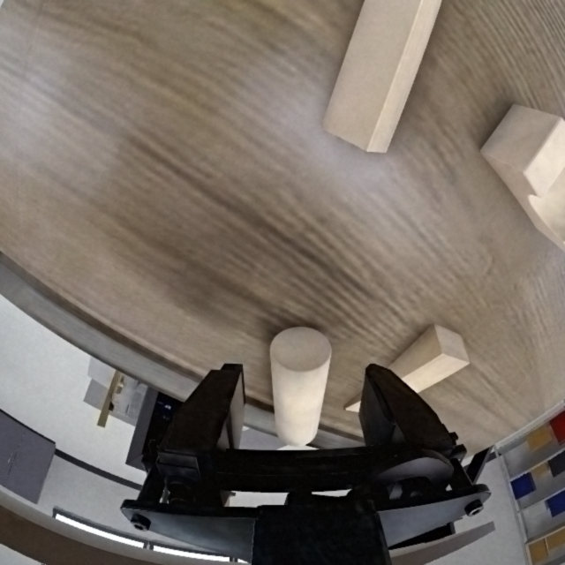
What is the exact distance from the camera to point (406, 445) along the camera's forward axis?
69 millimetres

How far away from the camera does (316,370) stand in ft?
0.413

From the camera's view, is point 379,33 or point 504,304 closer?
point 379,33

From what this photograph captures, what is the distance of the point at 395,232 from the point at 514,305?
0.351ft

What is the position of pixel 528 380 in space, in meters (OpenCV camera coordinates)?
(0.238, 0.094, 0.203)

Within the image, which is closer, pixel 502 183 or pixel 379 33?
pixel 379 33

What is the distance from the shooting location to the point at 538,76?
6.7 cm

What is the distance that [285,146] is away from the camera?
0.096 meters

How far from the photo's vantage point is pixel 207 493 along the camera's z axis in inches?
2.78

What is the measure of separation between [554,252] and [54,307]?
0.994 feet

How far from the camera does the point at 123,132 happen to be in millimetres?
90

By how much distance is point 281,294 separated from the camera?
0.447 ft

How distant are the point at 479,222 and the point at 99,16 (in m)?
0.179

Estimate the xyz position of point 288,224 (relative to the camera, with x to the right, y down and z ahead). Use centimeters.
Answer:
(0.2, -2.3, 11.5)

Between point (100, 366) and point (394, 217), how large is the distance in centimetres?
172.2

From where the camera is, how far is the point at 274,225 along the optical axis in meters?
0.115

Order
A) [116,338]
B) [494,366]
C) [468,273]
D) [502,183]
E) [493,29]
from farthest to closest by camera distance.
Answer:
1. [494,366]
2. [116,338]
3. [468,273]
4. [502,183]
5. [493,29]
